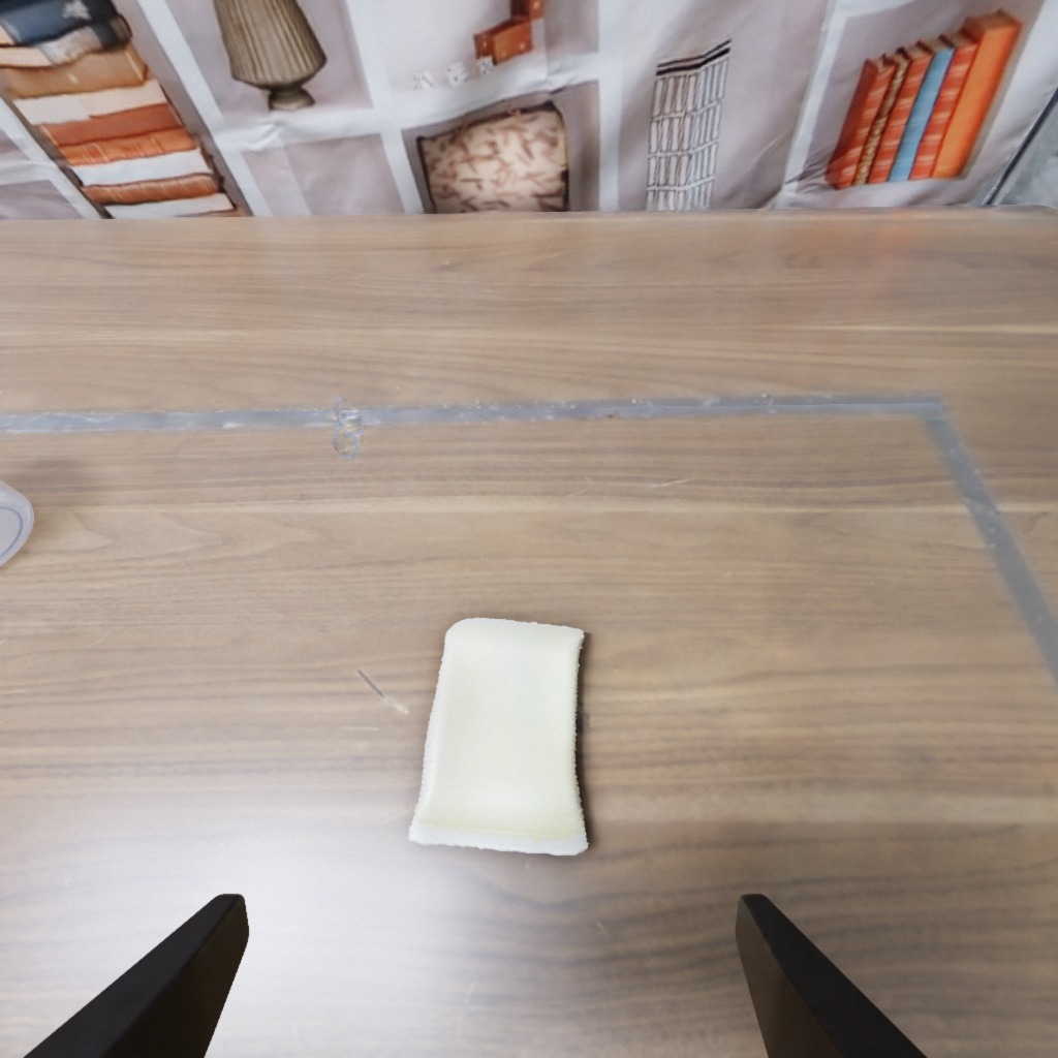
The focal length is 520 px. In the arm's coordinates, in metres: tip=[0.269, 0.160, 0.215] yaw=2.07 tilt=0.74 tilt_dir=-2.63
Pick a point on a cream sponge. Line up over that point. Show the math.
Cream sponge: pixel (497, 717)
Spot straight below the gripper: (519, 860)
Gap right in the image ≈ -0.011 m
Gap up in the image ≈ 0.061 m
Image right, in the arm's axes = (cos(yaw), sin(yaw)) = (cos(2.07), sin(2.07)) = (-0.479, 0.878)
Image up, in the arm's axes = (-sin(yaw), cos(yaw)) = (-0.878, -0.479)
Move = gap right × image right + gap up × image up = -0.011 × (-0.479, 0.878) + 0.061 × (-0.878, -0.479) = (-0.048, -0.039) m
Target = tip + move = (0.269, 0.160) + (-0.048, -0.039) = (0.221, 0.121) m
Length of the move = √((-0.048)² + (-0.039)²) = 0.062 m
Already lined up (within 0.02 m)? 0.062 ≥ 0.02, so no
